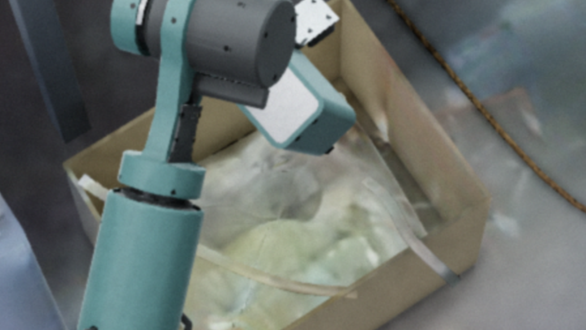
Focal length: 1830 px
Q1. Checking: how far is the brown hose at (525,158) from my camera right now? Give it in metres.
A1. 2.34 m

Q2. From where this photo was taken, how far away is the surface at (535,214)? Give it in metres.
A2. 2.32 m

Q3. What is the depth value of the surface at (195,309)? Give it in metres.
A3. 2.21 m

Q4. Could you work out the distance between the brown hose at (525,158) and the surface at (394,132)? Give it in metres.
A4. 0.18 m

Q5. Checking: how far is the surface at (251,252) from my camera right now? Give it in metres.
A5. 2.16 m

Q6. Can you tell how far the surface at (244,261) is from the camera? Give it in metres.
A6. 2.18 m

